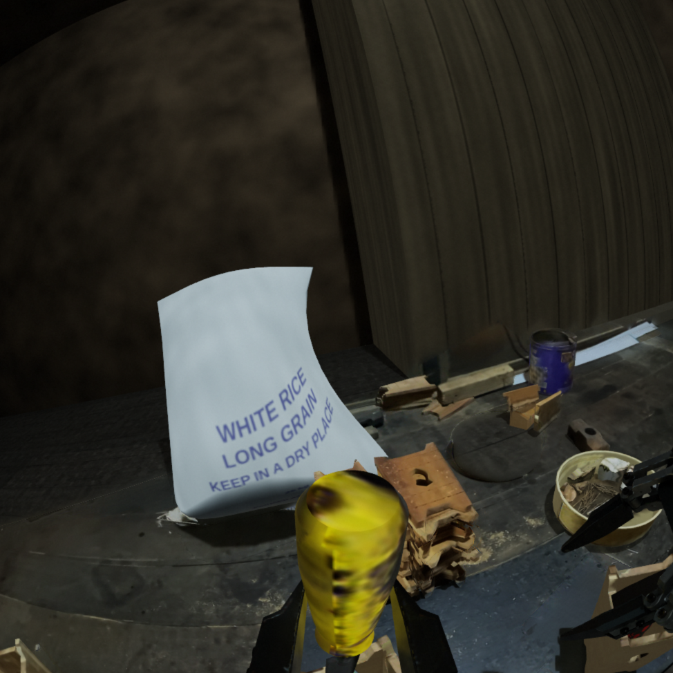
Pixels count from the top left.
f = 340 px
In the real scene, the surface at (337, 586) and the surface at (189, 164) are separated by 1.938 m, point to point.
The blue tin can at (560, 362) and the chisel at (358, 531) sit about 1.113 m from each other.
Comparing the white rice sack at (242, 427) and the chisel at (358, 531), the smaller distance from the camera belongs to the chisel.
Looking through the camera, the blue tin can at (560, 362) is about 0.941 m away.
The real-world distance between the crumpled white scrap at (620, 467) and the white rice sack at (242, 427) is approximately 0.769 m.
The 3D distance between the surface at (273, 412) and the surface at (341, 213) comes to 1.433 m.
